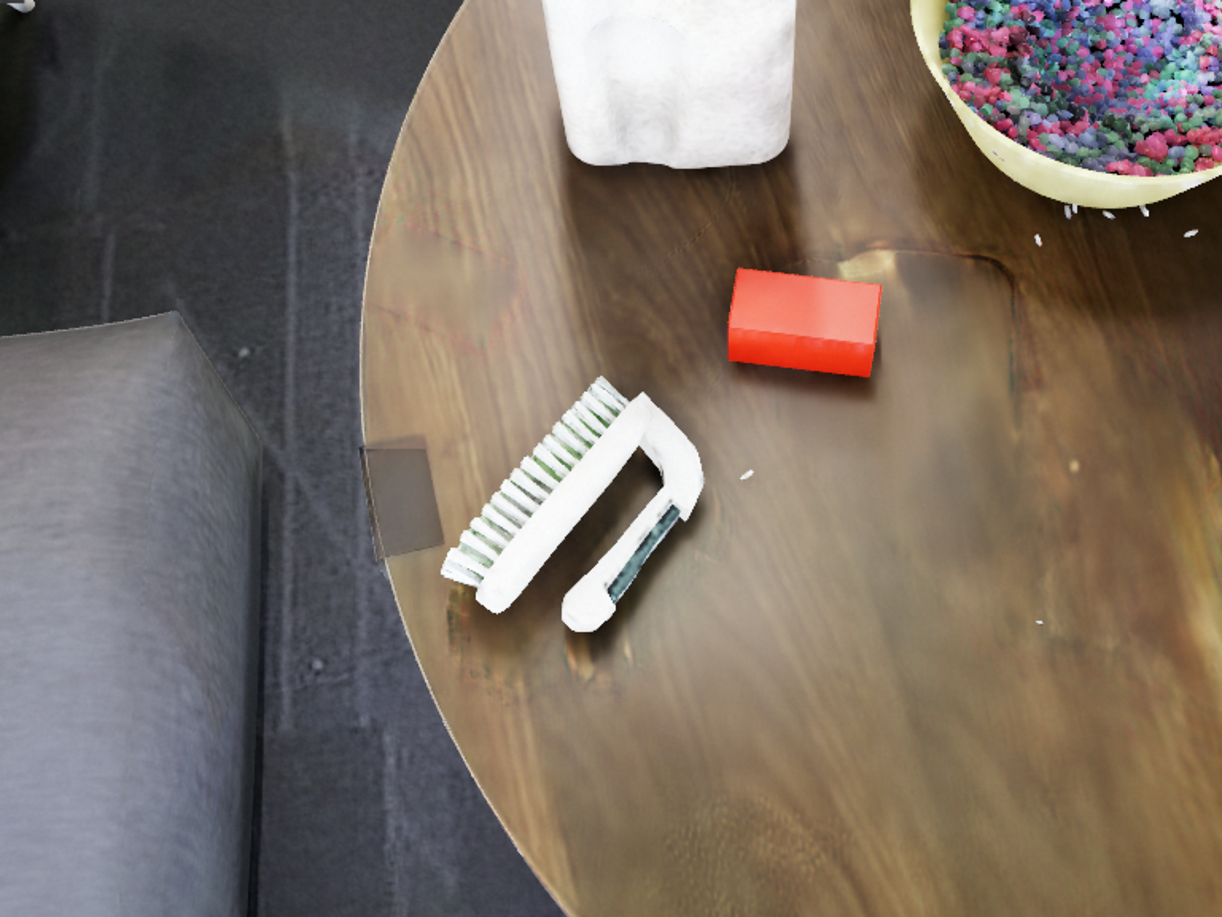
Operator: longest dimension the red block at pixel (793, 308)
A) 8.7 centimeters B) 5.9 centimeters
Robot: B) 5.9 centimeters
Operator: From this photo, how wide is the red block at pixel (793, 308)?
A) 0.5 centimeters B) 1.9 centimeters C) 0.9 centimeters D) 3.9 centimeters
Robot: D) 3.9 centimeters
